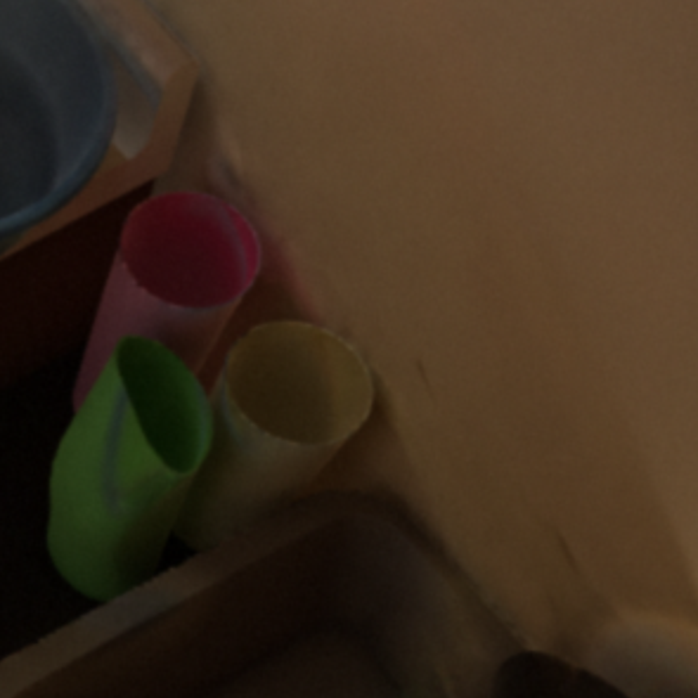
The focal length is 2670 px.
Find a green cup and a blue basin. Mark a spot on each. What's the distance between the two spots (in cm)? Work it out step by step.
Green cup: at (100, 467), depth ≈ 151.3 cm
Blue basin: at (13, 36), depth ≈ 162.1 cm
Difference across the image ≈ 25.1 cm
Depth difference = 162.1 - 151.3 = 10.8 cm
Distance = sqrt(difference across the image^2 + depth difference^2) = sqrt(25.1^2 + 10.8^2) = 27.3 cm
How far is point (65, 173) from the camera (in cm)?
155.8
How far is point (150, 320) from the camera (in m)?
1.570
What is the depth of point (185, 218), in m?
1.620
